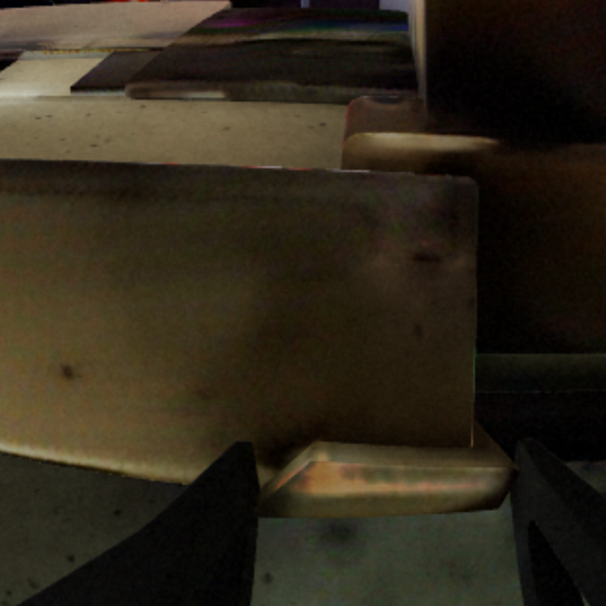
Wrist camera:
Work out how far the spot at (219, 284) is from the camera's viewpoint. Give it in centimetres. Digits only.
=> 12.0
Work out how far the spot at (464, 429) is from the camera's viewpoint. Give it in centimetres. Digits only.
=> 11.7
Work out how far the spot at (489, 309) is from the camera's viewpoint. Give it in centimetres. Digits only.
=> 17.3
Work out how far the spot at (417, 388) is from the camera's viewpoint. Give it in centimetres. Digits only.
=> 11.7
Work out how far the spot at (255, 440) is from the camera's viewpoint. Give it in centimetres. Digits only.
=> 12.0
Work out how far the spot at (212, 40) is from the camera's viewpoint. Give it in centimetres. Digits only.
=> 24.5
